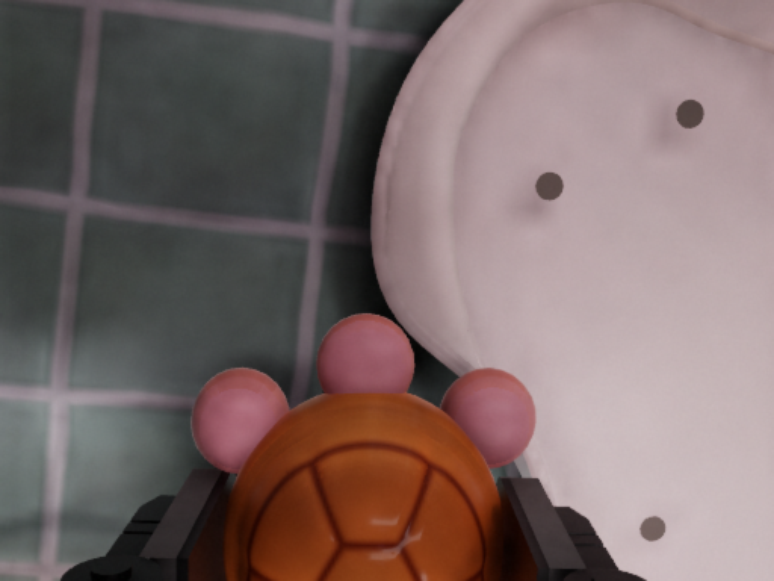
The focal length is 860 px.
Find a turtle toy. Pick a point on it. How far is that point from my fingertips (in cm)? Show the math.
Where the fingertips would meet: pixel (364, 536), depth ≈ 14.7 cm
Turtle toy: pixel (312, 463), depth ≈ 13.0 cm
Ahead = object depth − fingertip depth = 13.0 − 14.7 = -1.7 cm
Right of the fingertips ≈ -0.7 cm
Down from the fingertips ≈ -1.6 cm
Straight-line distance = √(ahead² + right² + down²) = √((-1.7)² + (-0.7)² + (-1.6)²) = 2.4 cm
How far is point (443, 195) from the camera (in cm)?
16.8
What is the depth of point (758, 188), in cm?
17.5
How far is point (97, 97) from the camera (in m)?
0.17
